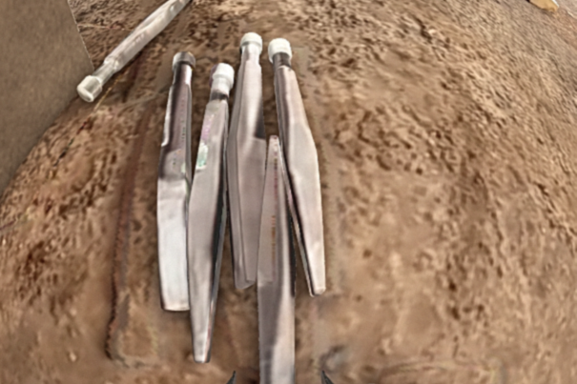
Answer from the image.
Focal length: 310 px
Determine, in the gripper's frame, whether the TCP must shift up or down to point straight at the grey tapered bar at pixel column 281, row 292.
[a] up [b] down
[a]
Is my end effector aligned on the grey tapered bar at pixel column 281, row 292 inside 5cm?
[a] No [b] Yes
[b]
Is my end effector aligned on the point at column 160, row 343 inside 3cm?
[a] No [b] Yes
[a]
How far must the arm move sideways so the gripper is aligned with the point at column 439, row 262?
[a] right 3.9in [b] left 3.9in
[a]
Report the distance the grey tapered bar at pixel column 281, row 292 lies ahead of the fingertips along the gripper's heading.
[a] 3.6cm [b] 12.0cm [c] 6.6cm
[a]
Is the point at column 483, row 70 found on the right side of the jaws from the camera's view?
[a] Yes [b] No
[a]
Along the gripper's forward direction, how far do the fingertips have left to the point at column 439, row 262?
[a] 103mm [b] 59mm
[b]
